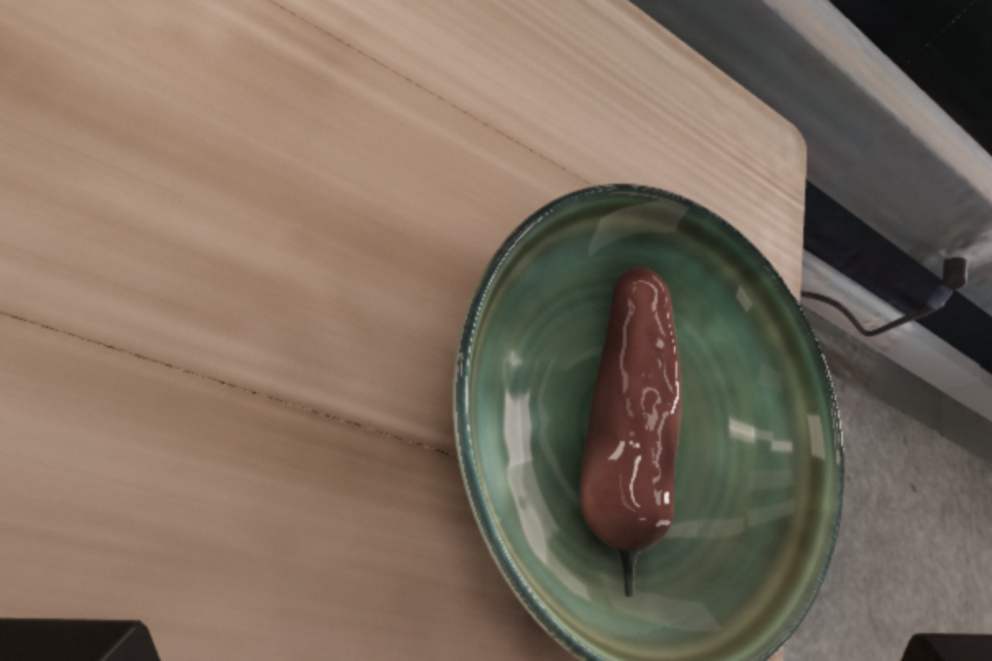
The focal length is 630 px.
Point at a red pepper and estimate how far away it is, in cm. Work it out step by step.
Pixel: (632, 437)
Endpoints: (621, 560), (646, 269)
Size in pixels = √((646 − 621)² + (560 − 269)²) = 292 px
Actual size ≈ 12.5 cm
Depth = focal length × actual size ÷ size in pixels = 630 × 12.5 ÷ 292 = 27.0 cm
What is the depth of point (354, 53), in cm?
27.5
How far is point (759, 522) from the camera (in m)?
0.29
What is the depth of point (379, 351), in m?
0.25
